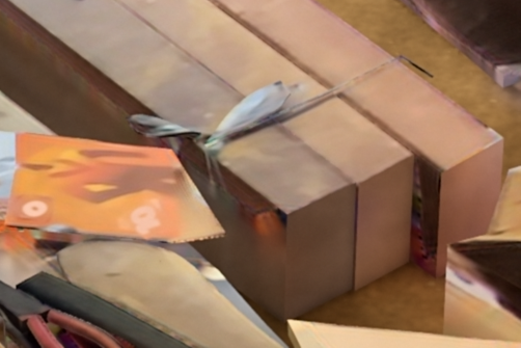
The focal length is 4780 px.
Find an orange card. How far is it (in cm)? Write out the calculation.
Position in the image: (139, 187)
Opposite edges: (12, 179), (204, 200)
Apparent size = √((204 - 12)² + (200 - 179)²) = 193 px
Real size ≈ 12.8 cm
Depth = focal length · real size / apparent size = 4780 · 12.8 / 193 = 317.0 cm
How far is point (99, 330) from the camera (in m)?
3.03
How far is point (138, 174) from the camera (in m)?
3.21
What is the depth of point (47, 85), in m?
3.57
